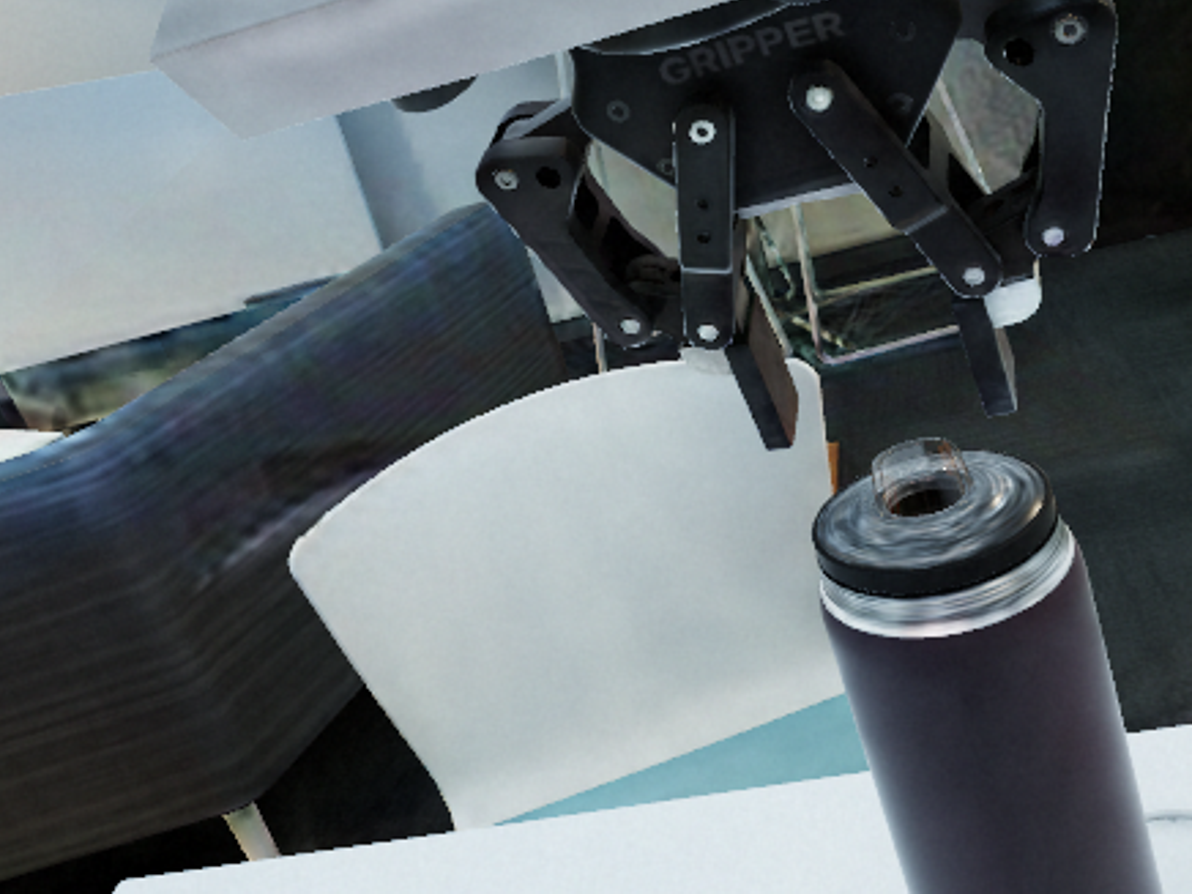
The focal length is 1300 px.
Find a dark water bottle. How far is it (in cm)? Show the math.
Location: (1010, 739)
Opposite edges: (866, 763), (1117, 702)
Apparent size = √((1117 - 866)² + (763 - 702)²) = 258 px
Physical size ≈ 8.2 cm
Distance = focal length × physical size / apparent size = 1300 × 8.2 / 258 = 41.3 cm
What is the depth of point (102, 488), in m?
1.531
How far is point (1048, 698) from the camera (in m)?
0.392
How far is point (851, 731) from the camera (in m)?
1.105
